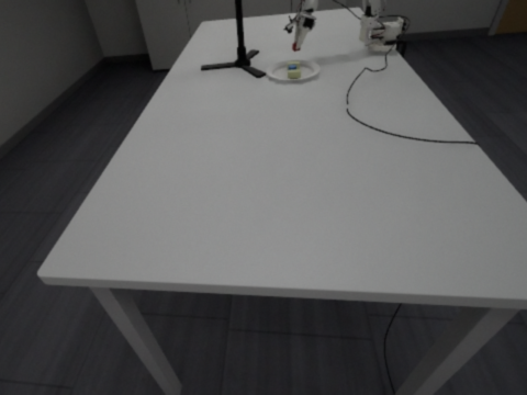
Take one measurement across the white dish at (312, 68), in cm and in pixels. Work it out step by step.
True size ~ 17.3 cm
Edge pixels: (265, 70), (320, 70)
Size in pixels = 320 - 265 = 55 px
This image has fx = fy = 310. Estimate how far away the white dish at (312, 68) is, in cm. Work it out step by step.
Distance from the camera = focal length * true size / size in pixels = 310 * 17.3 / 55 = 97.5 cm
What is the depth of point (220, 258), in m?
0.499
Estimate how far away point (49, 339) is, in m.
1.194
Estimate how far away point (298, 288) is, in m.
0.445
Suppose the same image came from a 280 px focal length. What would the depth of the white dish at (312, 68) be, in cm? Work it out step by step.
Distance from the camera = focal length * true size / size in pixels = 280 * 17.3 / 55 = 88.1 cm
